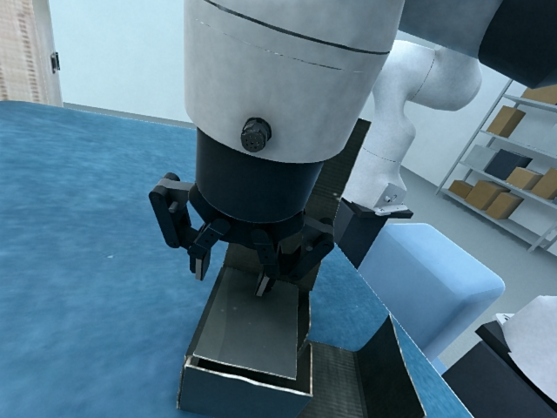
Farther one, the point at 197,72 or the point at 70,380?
The point at 70,380.
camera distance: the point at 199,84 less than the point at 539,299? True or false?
True.
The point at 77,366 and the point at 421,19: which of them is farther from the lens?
The point at 77,366.
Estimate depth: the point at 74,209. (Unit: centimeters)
Approximately 41.4 cm.
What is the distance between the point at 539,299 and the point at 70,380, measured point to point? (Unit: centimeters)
Approximately 61.2 cm.
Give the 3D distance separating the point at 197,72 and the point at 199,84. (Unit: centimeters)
Approximately 0.4 cm.
